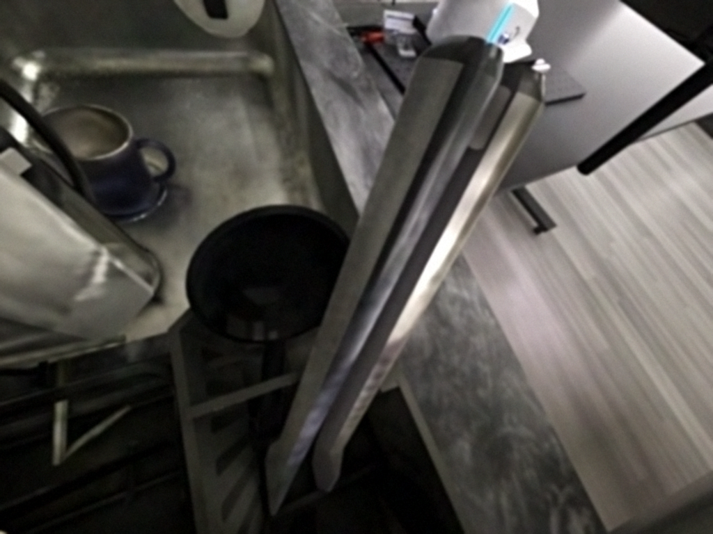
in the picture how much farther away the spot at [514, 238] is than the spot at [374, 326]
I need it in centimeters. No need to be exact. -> The spot at [514, 238] is farther by 128cm.
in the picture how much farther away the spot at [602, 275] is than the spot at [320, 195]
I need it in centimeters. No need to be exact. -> The spot at [602, 275] is farther by 96cm.
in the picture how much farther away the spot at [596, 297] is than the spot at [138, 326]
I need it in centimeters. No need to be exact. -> The spot at [596, 297] is farther by 98cm.
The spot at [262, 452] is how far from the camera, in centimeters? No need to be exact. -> Looks like 14cm.
